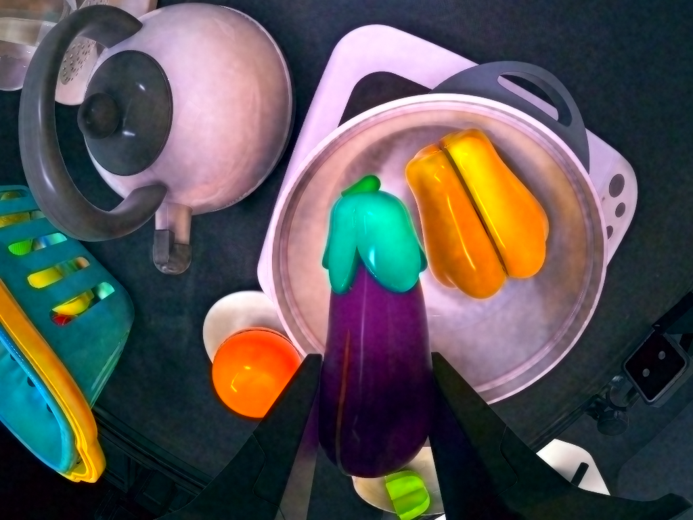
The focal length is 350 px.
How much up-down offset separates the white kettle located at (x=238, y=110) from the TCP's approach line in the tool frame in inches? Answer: up: 2.6 inches
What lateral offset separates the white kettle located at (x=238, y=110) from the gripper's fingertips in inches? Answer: left: 2.1 inches
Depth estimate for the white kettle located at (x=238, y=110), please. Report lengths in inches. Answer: 5.5 inches
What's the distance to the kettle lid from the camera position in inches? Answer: 4.7 inches
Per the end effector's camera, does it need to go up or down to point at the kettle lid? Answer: up
